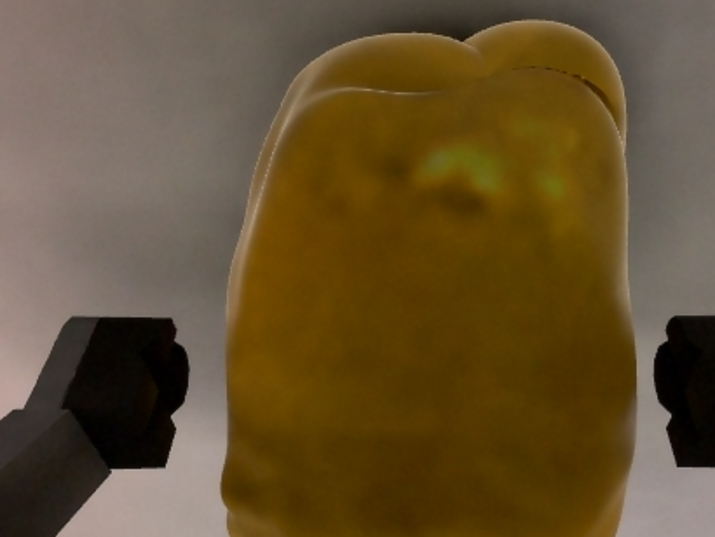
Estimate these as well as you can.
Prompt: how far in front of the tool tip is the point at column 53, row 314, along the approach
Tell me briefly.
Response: Something like 3.8 centimetres.

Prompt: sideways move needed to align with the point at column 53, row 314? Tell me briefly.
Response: Best guess: 9.1 centimetres to the left.

